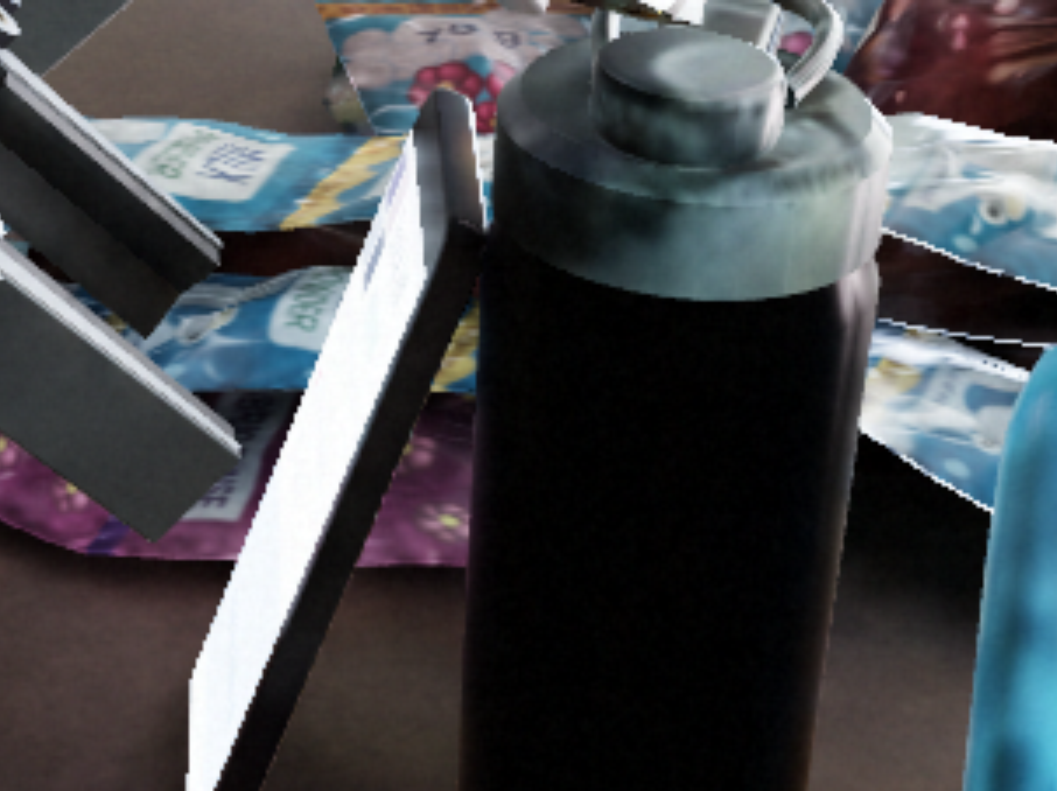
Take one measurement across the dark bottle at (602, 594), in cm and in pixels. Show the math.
Actual size ≈ 7.1 cm
Edges: (465, 581), (832, 618)
Apparent size = √((832 − 465)² + (618 − 581)²) = 369 px
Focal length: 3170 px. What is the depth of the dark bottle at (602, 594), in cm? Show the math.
Depth = focal length × actual size ÷ apparent size = 3170 × 7.1 ÷ 369 = 61.0 cm
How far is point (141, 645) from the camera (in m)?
0.721
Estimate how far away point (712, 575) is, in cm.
58.5
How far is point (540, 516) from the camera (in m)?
0.584
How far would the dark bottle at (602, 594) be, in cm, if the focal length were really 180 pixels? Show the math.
Depth = focal length × actual size ÷ apparent size = 180 × 7.1 ÷ 369 = 3.5 cm
